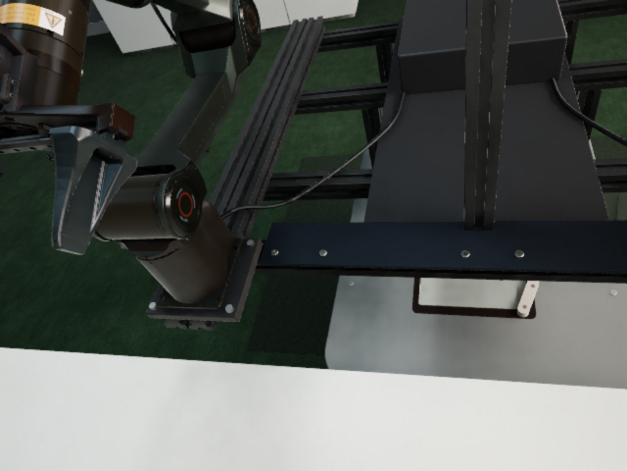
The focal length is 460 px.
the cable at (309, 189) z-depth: 0.641 meters.
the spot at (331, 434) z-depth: 0.453 meters.
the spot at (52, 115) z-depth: 0.294 meters.
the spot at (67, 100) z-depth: 0.325 meters.
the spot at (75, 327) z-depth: 1.649 meters.
